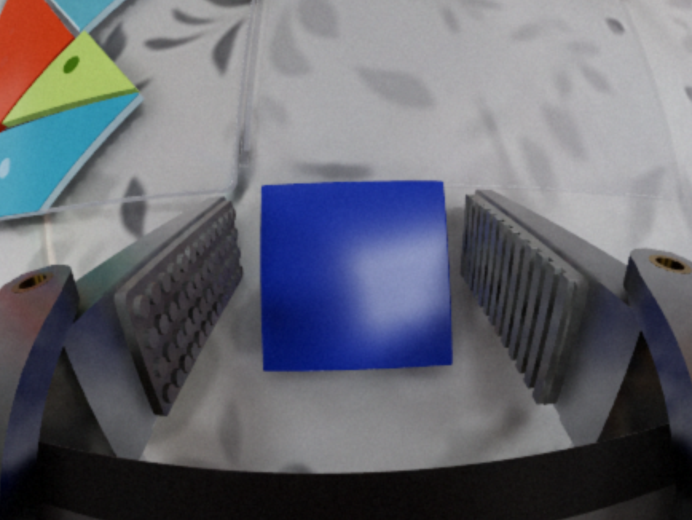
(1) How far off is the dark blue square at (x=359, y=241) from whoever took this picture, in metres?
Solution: Roughly 0.10 metres.
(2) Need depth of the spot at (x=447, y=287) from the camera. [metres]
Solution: Roughly 0.10 metres from the viewpoint.
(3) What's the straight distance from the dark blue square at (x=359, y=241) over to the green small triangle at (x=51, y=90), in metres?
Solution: The distance is about 0.13 metres.
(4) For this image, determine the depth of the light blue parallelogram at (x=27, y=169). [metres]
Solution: 0.10 metres.
